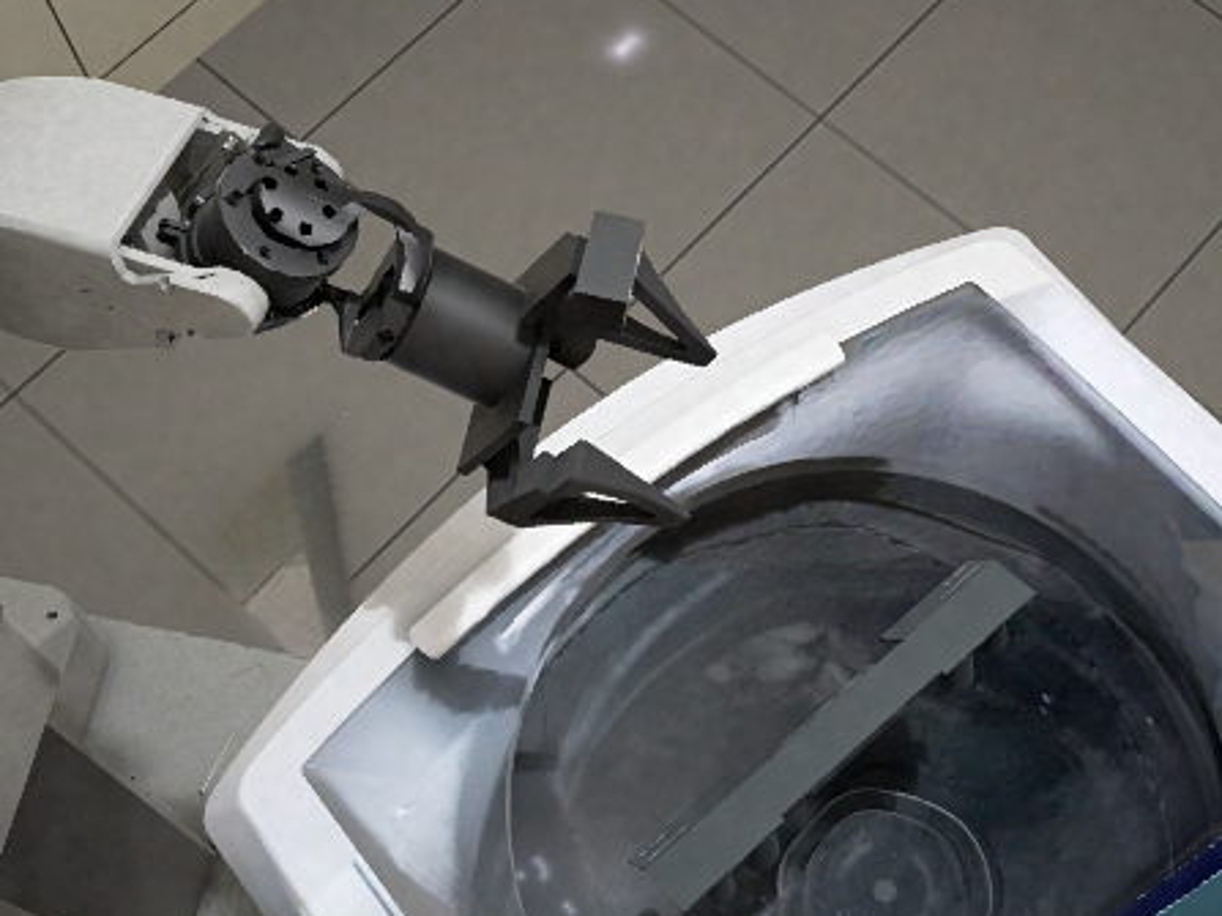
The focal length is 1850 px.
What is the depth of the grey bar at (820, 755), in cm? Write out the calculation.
Actual size ≈ 24.3 cm
Edges: (667, 892), (1019, 579)
Size in the image = sqrt((1019 - 667)^2 + (892 - 579)^2) = 471 px
Distance = focal length * actual size / size in the image = 1850 * 24.3 / 471 = 95.4 cm
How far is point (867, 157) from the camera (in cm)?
224.8
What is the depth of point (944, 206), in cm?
222.4
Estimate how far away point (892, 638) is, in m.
0.974
